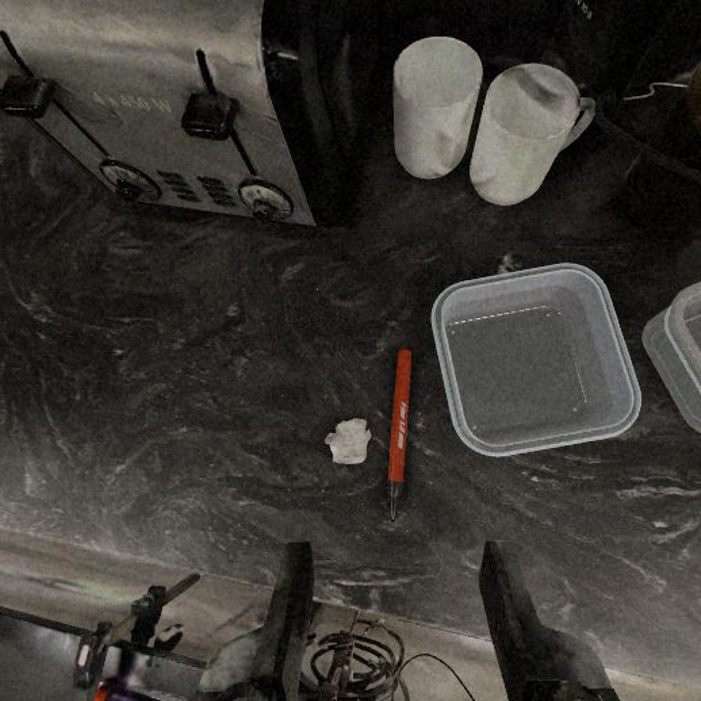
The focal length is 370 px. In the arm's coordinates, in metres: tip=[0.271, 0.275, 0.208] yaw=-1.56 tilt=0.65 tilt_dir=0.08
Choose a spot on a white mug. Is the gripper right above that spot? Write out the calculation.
White mug: at (431, 118)
Going straight down, the gripper lands at: (398, 489)
Offset right in the picture ≈ 0.033 m
Offset up in the picture ≈ 0.321 m
Picture right, in the arm's axes = (cos(yaw), sin(yaw)) = (cos(-1.56), sin(-1.56)) = (0.011, -1.000)
Picture up, in the arm's axes = (-sin(yaw), cos(yaw)) = (1.000, 0.011)
Move = offset right · picture right + offset up · picture up = 0.033 · (0.011, -1.000) + 0.321 · (1.000, 0.011) = (0.321, -0.029) m
Target = tip + move = (0.271, 0.275) + (0.321, -0.029) = (0.592, 0.246) m
Distance to move = √(0.321² + (-0.029)²) = 0.322 m
Lined up (within 0.02 m)? 0.322 ≥ 0.02, so no
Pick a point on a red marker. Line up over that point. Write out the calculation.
Red marker: at (395, 493)
Going straight down, the gripper lands at: (398, 489)
Offset right in the picture ≈ -0.002 m
Offset up in the picture ≈ -0.003 m
Picture right, in the arm's axes = (cos(yaw), sin(yaw)) = (cos(-1.56), sin(-1.56)) = (0.011, -1.000)
Picture up, in the arm's axes = (-sin(yaw), cos(yaw)) = (1.000, 0.011)
Move = offset right · picture right + offset up · picture up = -0.002 · (0.011, -1.000) + (-0.003) · (1.000, 0.011) = (-0.003, 0.002) m
Target = tip + move = (0.271, 0.275) + (-0.003, 0.002) = (0.268, 0.277) m
Distance to move = √((-0.003)² + 0.002²) = 0.004 m
Lined up before moving (within 0.02 m)? 0.004 < 0.02, so yes
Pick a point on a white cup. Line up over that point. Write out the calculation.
White cup: at (500, 163)
Going straight down, the gripper lands at: (398, 489)
Offset right in the picture ≈ 0.096 m
Offset up in the picture ≈ 0.291 m
Picture right, in the arm's axes = (cos(yaw), sin(yaw)) = (cos(-1.56), sin(-1.56)) = (0.011, -1.000)
Picture up, in the arm's axes = (-sin(yaw), cos(yaw)) = (1.000, 0.011)
Move = offset right · picture right + offset up · picture up = 0.096 · (0.011, -1.000) + 0.291 · (1.000, 0.011) = (0.292, -0.093) m
Target = tip + move = (0.271, 0.275) + (0.292, -0.093) = (0.563, 0.182) m
Distance to move = √(0.292² + (-0.093)²) = 0.306 m
Lined up before moving (within 0.02 m)? 0.306 ≥ 0.02, so no
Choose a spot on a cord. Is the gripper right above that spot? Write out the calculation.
Cord: at (602, 98)
Going straight down, the gripper lands at: (398, 489)
Offset right in the picture ≈ 0.179 m
Offset up in the picture ≈ 0.329 m
Picture right, in the arm's axes = (cos(yaw), sin(yaw)) = (cos(-1.56), sin(-1.56)) = (0.011, -1.000)
Picture up, in the arm's axes = (-sin(yaw), cos(yaw)) = (1.000, 0.011)
Move = offset right · picture right + offset up · picture up = 0.179 · (0.011, -1.000) + 0.329 · (1.000, 0.011) = (0.331, -0.175) m
Target = tip + move = (0.271, 0.275) + (0.331, -0.175) = (0.602, 0.100) m
Distance to move = √(0.331² + (-0.175)²) = 0.374 m
Lined up (within 0.02 m)? 0.374 ≥ 0.02, so no
